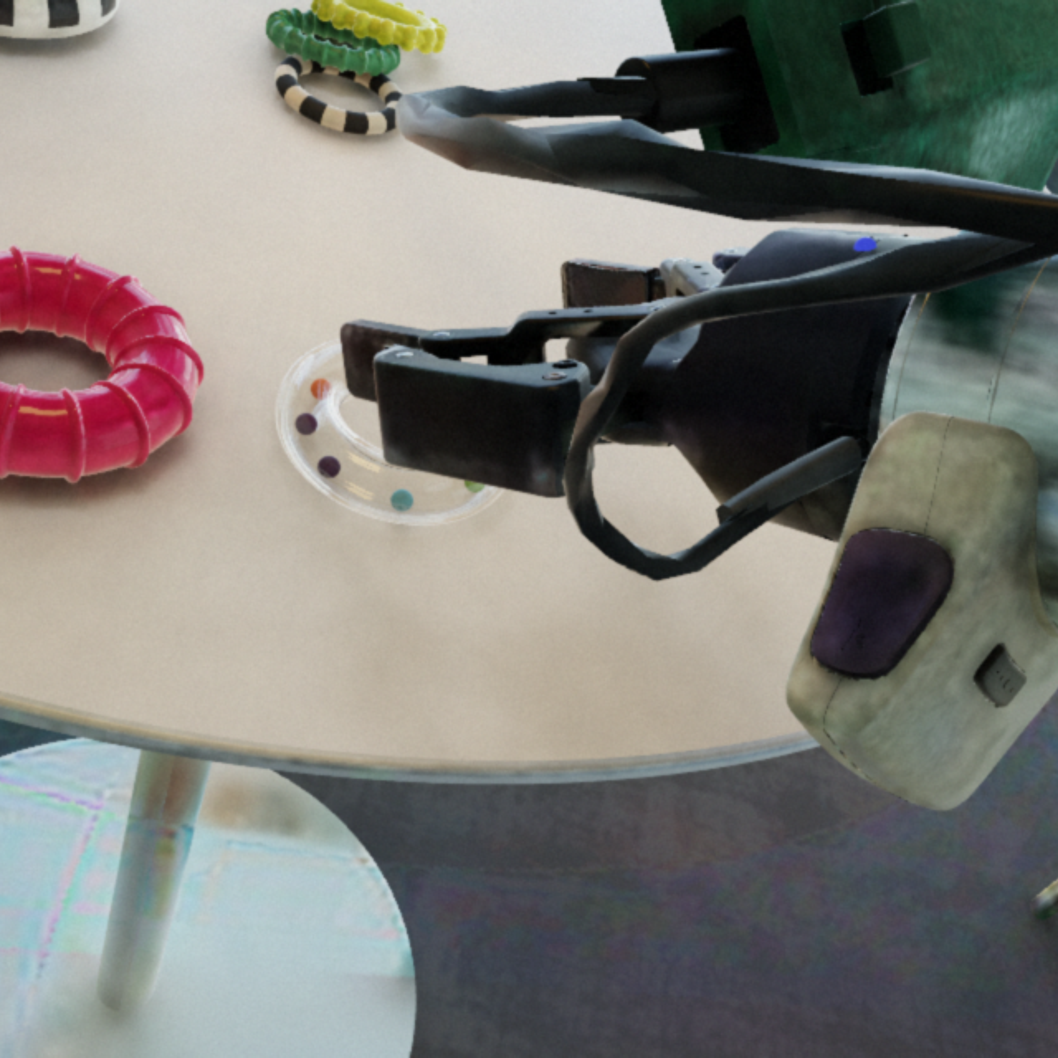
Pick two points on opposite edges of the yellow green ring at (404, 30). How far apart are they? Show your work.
Physical span ≈ 6.6 cm
Edges: (310, 5), (446, 36)
Span in the image = √((446 - 310)² + (36 - 5)²) = 139 px
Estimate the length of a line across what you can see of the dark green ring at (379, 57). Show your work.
Physical span ≈ 6.1 cm
Edges: (267, 19), (393, 70)
Span in the image = √((393 - 267)² + (70 - 19)²) = 136 px
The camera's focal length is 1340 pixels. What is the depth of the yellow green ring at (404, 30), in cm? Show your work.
Depth = focal length × physical span / span in the image = 1340 × 6.6 / 139 = 63.6 cm
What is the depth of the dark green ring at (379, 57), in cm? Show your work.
Depth = focal length × physical span / span in the image = 1340 × 6.1 / 136 = 60.1 cm
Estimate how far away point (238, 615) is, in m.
0.390
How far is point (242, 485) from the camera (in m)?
0.427
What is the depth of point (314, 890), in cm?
149.3
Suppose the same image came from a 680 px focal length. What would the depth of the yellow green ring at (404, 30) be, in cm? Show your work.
Depth = focal length × physical span / span in the image = 680 × 6.6 / 139 = 32.3 cm
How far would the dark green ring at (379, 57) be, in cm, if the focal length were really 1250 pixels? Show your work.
Depth = focal length × physical span / span in the image = 1250 × 6.1 / 136 = 56.1 cm
